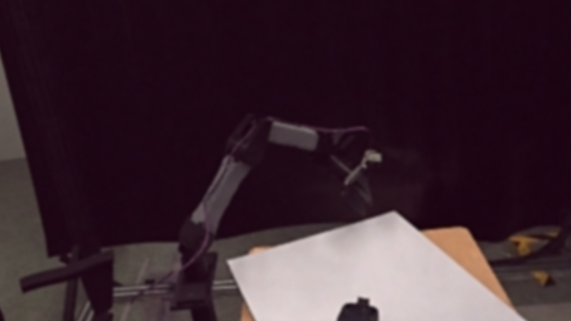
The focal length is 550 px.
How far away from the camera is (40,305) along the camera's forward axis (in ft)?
8.467

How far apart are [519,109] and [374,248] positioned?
132.0cm

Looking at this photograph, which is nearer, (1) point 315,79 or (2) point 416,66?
(2) point 416,66

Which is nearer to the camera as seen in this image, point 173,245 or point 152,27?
point 152,27

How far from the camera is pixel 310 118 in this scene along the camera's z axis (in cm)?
278.4

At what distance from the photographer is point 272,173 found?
2.883 m

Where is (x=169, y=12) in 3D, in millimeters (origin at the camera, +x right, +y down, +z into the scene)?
(-552, -702, 2545)

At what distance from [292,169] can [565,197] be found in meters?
1.220

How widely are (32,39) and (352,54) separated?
4.651ft

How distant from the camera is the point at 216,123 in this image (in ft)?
9.032

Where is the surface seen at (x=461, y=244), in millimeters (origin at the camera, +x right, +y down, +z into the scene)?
(458, 217, 1511)

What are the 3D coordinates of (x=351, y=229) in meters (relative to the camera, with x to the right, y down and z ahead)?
(0.184, 0.193, 1.604)

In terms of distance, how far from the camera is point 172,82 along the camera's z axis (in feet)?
8.857

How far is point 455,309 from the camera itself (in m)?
1.255

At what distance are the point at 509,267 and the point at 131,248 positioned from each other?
1.836 metres

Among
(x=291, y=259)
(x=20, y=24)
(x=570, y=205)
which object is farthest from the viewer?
(x=570, y=205)

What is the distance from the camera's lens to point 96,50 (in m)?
2.670

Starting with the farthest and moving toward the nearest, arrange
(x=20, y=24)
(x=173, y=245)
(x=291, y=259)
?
(x=173, y=245) → (x=20, y=24) → (x=291, y=259)

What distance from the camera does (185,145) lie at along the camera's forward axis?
2.801 m

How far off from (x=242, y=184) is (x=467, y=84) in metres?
1.184

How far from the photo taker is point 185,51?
261.1 centimetres

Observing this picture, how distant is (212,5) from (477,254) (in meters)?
1.664
